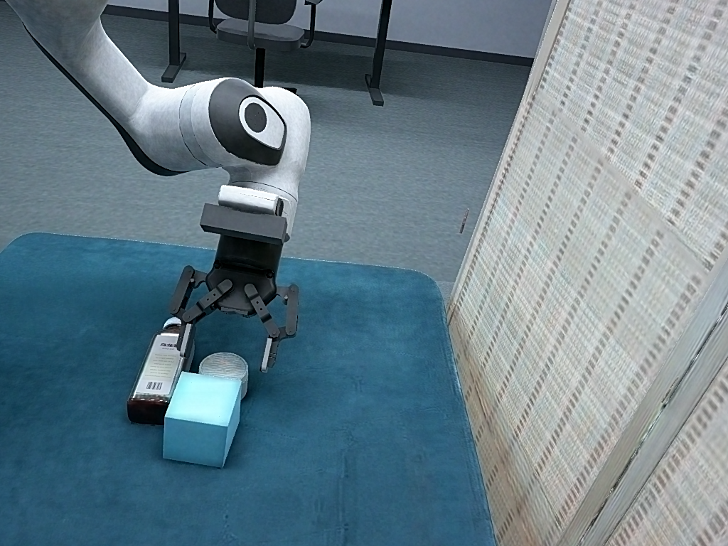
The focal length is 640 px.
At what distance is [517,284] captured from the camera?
89.2 cm

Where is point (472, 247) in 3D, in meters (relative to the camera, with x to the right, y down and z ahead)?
(0.174, -0.042, 1.029)

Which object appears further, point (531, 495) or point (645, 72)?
point (531, 495)

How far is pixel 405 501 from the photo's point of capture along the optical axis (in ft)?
2.329

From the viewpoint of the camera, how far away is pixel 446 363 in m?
0.925

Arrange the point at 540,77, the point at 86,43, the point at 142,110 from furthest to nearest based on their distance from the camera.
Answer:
the point at 540,77 > the point at 142,110 > the point at 86,43

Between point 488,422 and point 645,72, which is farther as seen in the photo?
point 488,422

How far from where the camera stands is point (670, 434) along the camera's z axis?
0.605 meters

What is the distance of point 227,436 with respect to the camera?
2.278 ft

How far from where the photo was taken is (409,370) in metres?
0.900

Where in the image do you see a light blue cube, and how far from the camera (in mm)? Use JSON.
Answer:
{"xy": [195, 421], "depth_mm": 676}

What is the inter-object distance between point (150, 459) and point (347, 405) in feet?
0.809

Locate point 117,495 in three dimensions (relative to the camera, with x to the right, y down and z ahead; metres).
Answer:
(-0.256, 0.231, 0.666)

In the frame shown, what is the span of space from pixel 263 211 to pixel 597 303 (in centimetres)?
38.7

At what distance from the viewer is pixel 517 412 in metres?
0.870

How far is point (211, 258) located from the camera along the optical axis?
1074 millimetres

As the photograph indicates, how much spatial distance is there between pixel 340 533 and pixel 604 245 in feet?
1.392

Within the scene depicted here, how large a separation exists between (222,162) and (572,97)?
43.7 centimetres
